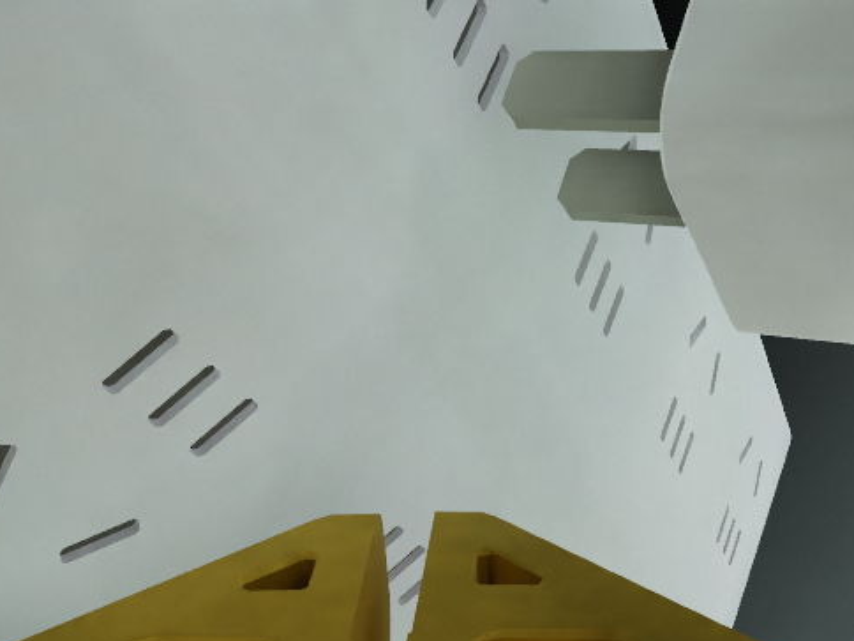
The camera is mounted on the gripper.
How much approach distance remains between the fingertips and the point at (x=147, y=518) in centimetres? Around 0.6 cm.
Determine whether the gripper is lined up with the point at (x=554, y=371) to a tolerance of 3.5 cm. Yes.
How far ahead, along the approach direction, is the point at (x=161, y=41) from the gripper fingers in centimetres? Around 0.6 cm.
